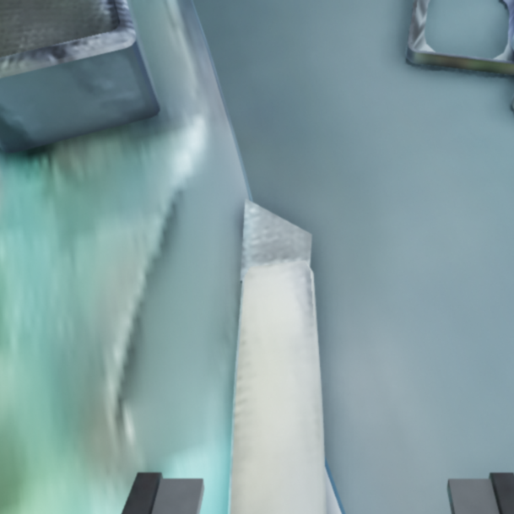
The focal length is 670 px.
Question: Estimate the distance from the fingertips to the white flat bar. Tell me briefly.
Answer: The gap is 55 millimetres.

Question: I need the approach-axis distance from the fingertips to the surface at (91, 16). Tell me briefly.
Answer: 134 millimetres from the fingertips.

Question: Which way should the end effector shift to line up with the surface at (91, 16), left or right? Tell me briefly.
Answer: Left.

Question: How far must I push the gripper forward so the fingertips line up with the surface at (507, 213)? Tell me briefly.
Answer: Around 105 millimetres forward.

